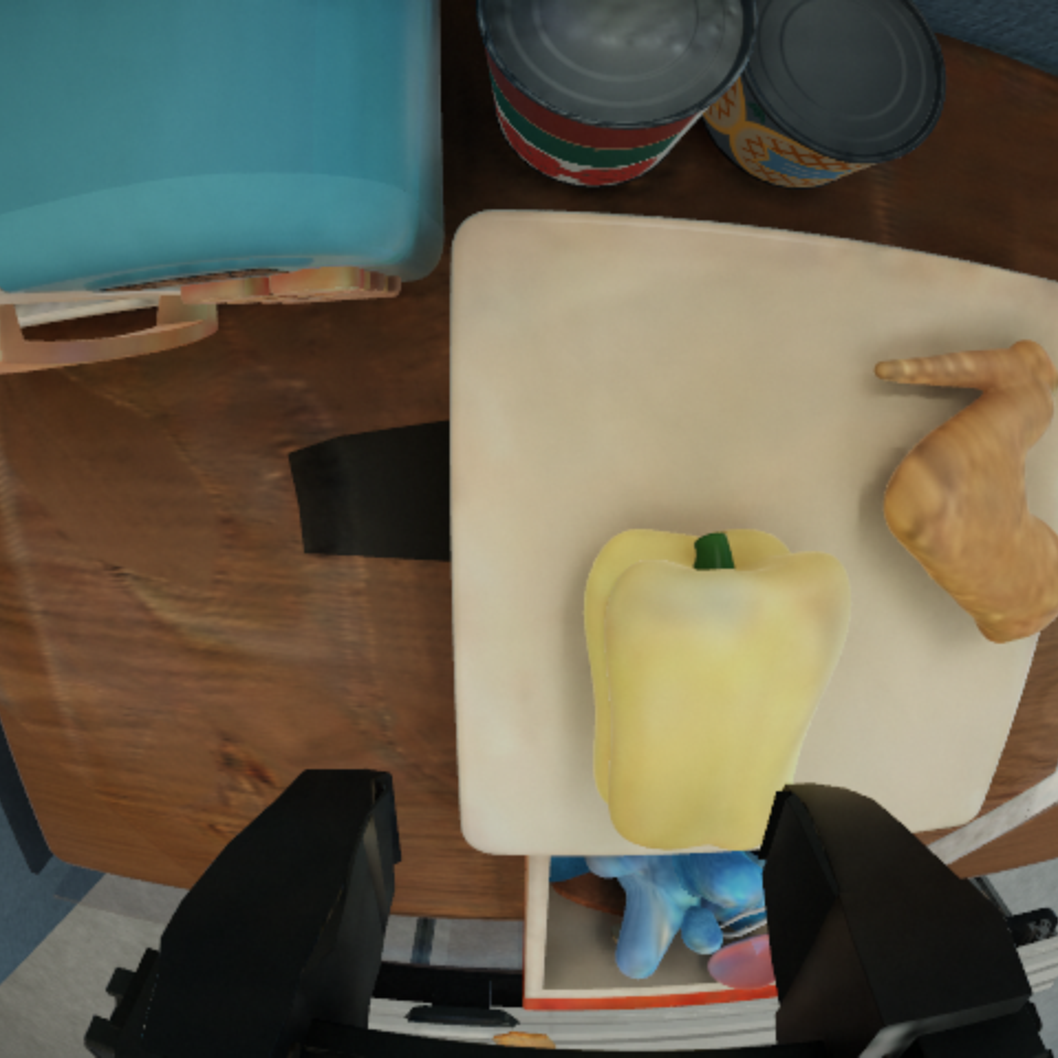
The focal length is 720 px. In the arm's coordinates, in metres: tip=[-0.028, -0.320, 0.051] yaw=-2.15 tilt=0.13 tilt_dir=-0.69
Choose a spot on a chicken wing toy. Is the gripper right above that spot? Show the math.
Chicken wing toy: at (977, 534)
Going straight down, the gripper lands at: (565, 632)
Offset right in the image: about 0.080 m
Offset up in the image: about 0.027 m
Image right, in the arm's axes = (cos(yaw), sin(yaw)) = (cos(-2.15), sin(-2.15)) = (-0.547, -0.837)
Image up, in the arm's axes = (-sin(yaw), cos(yaw)) = (0.837, -0.547)
Move = offset right * image right + offset up * image up = 0.080 * (-0.547, -0.837) + 0.027 * (0.837, -0.547) = (-0.021, -0.082) m
Goal = tip + move = (-0.028, -0.320) + (-0.021, -0.082) = (-0.049, -0.402) m
Length of the move = sqrt((-0.021)^2 + (-0.082)^2) = 0.085 m
Lined up (within 0.02 m)? 0.085 >= 0.02, so no
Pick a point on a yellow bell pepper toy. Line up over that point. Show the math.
Yellow bell pepper toy: at (754, 677)
Going straight down, the gripper lands at: (565, 632)
Offset right in the image: about 0.029 m
Offset up in the image: about 0.010 m (as if seen from straight overhead; perspective puts the point's pixel below the landing spot)
Image right, in the arm's axes = (cos(yaw), sin(yaw)) = (cos(-2.15), sin(-2.15)) = (-0.547, -0.837)
Image up, in the arm's axes = (-sin(yaw), cos(yaw)) = (0.837, -0.547)
Move = offset right * image right + offset up * image up = 0.029 * (-0.547, -0.837) + 0.010 * (0.837, -0.547) = (-0.007, -0.030) m
Goal = tip + move = (-0.028, -0.320) + (-0.007, -0.030) = (-0.035, -0.350) m
Length of the move = sqrt((-0.007)^2 + (-0.030)^2) = 0.031 m
Lined up to begin with (within 0.02 m)? 0.031 >= 0.02, so no
